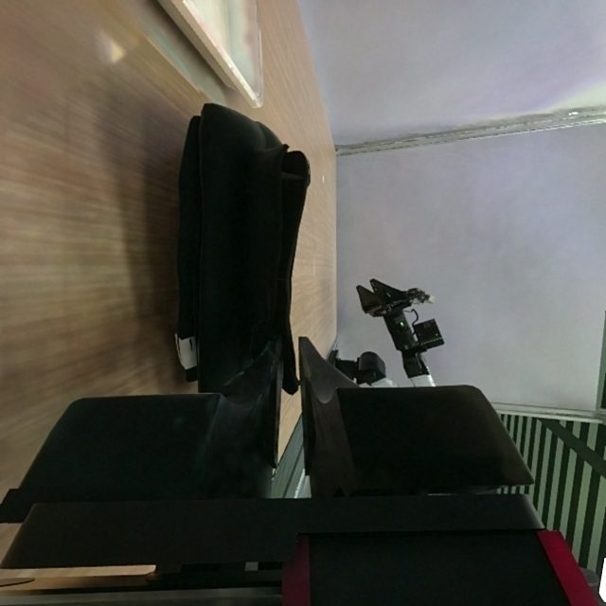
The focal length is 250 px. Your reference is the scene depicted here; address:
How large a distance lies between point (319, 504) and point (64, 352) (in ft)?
0.388

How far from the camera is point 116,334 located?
0.118 m

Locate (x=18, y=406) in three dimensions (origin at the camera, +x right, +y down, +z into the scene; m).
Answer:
(-0.096, 0.035, 0.085)

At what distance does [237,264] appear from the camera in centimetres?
14.7

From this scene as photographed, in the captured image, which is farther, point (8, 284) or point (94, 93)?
point (94, 93)

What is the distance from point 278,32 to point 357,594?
0.492m

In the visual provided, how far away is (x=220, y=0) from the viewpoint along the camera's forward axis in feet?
0.634

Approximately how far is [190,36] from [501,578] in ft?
0.822

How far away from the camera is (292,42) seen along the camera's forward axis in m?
0.388

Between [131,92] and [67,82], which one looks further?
[131,92]

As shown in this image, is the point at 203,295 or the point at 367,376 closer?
the point at 203,295

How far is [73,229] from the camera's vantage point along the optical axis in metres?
0.100

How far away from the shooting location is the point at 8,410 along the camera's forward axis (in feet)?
0.271

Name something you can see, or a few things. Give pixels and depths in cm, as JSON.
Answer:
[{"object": "black folded cloth", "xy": [231, 311], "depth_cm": 14.9}]

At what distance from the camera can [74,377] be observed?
101 mm

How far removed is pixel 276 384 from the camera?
85mm

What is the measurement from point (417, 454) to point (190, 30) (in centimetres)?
23.2

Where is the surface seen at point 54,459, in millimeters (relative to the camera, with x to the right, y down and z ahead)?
(-30, 19, 31)
